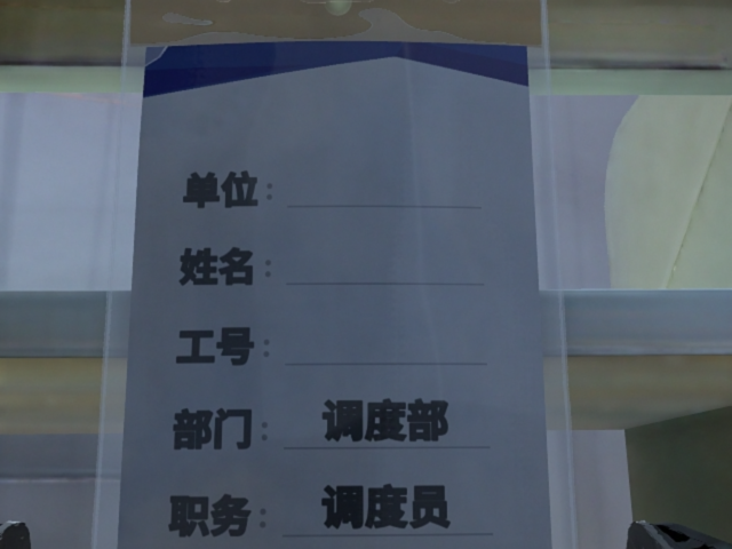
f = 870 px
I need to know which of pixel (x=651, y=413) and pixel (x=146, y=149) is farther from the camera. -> Pixel (x=651, y=413) sits farther back.
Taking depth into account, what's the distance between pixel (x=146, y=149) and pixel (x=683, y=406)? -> roughly 17.1 centimeters
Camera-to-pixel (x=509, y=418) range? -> Around 13.7 centimeters.
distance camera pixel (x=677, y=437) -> Somewhere near 28.6 centimeters.
